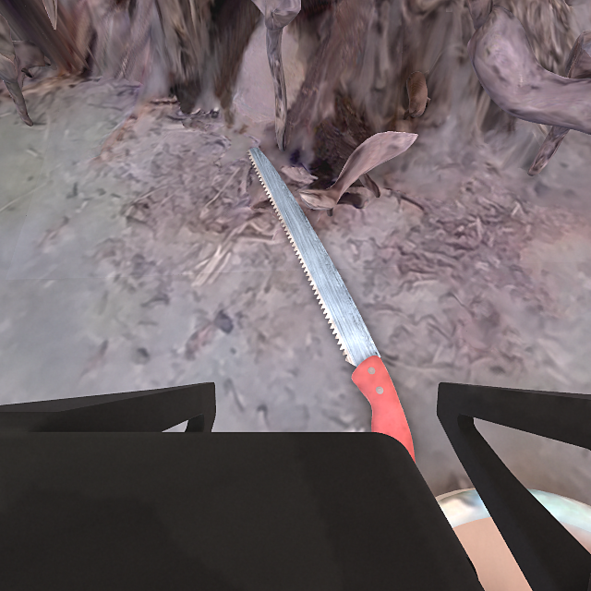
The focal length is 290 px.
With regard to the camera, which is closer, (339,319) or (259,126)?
(339,319)

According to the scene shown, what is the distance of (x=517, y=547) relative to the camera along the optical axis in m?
0.08

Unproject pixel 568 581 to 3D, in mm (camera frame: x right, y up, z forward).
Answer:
(63, -66, 66)

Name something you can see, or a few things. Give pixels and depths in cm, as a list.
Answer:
- hand saw (358, 334): 32.7 cm
- root (504, 48): 28.6 cm

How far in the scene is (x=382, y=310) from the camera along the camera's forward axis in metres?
0.34

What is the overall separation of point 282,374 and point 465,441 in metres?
0.26

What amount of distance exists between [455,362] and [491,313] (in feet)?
0.23

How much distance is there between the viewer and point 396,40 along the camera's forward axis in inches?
13.91

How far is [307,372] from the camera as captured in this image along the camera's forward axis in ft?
1.11

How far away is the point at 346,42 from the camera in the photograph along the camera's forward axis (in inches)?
14.36

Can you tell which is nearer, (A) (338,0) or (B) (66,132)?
(A) (338,0)

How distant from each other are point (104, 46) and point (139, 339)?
52.9cm

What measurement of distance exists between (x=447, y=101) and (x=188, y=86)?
0.41 meters

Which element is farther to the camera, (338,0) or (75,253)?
(75,253)

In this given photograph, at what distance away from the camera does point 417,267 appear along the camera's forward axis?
0.35 m

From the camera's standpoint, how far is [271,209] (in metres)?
0.41

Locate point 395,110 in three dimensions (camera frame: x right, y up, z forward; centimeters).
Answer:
(13.3, 24.7, 38.5)

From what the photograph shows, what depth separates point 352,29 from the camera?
357 millimetres
